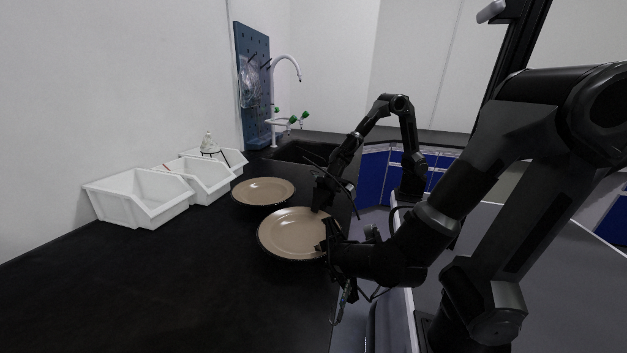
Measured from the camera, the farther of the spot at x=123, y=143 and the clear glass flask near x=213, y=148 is the clear glass flask near x=213, y=148.
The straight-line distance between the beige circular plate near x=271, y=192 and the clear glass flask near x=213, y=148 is 0.345 m.
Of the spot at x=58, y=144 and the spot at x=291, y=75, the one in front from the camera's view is the spot at x=58, y=144.
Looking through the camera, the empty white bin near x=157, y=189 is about 0.733 m away.
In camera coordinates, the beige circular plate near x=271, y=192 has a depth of 0.798 m.
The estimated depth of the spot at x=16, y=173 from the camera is 0.483 m.
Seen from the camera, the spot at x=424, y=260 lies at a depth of 0.257 m.
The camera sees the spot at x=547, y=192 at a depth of 0.226 m.
